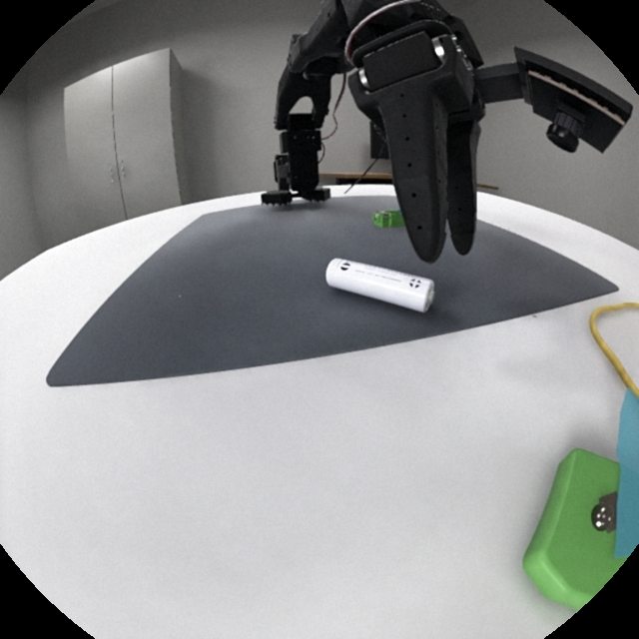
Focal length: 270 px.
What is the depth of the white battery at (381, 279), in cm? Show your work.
Physical size: about 1.3 cm
Edge pixels: (377, 298), (384, 268)
Size in the image = sqrt((384 - 377)^2 + (298 - 268)^2) = 31 px
Depth = focal length * physical size / size in the image = 270 * 1.3 / 31 = 11.3 cm
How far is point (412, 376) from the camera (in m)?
0.081
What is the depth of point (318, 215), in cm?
31.7
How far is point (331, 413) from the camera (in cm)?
7.1
